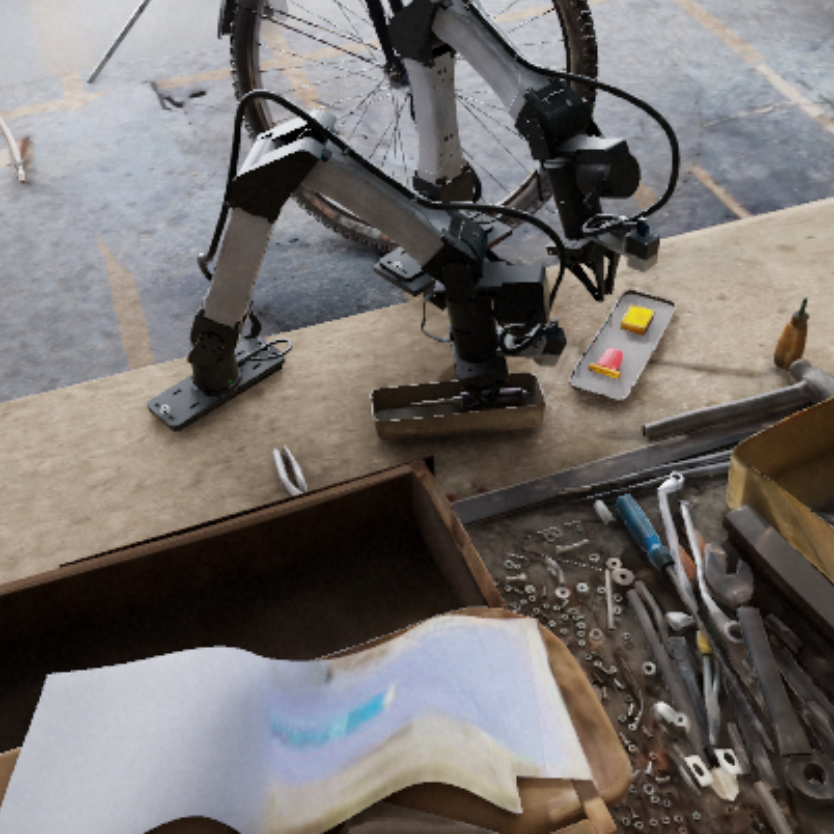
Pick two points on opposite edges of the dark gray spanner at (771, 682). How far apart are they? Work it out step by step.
True size ≈ 30.7 cm
Opposite edges: (710, 543), (824, 804)
Size in the image = √((824 − 710)² + (804 − 543)²) = 285 px
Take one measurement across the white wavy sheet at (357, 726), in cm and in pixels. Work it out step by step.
True size ≈ 45.0 cm
Opposite edges: (16, 762), (566, 705)
Size in the image = √((566 − 16)² + (762 − 705)²) = 553 px
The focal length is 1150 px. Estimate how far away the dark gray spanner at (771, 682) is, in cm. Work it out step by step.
Depth = focal length × true size ÷ size in the image = 1150 × 30.7 ÷ 285 = 123.9 cm
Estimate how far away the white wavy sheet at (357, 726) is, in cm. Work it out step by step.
Depth = focal length × true size ÷ size in the image = 1150 × 45.0 ÷ 553 = 93.6 cm
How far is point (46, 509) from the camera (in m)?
1.465
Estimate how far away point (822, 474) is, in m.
1.446
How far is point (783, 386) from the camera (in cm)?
157.1
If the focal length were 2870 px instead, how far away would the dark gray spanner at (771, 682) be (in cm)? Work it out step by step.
Depth = focal length × true size ÷ size in the image = 2870 × 30.7 ÷ 285 = 309.2 cm
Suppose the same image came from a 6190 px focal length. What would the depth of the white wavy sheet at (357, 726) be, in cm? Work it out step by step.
Depth = focal length × true size ÷ size in the image = 6190 × 45.0 ÷ 553 = 503.7 cm
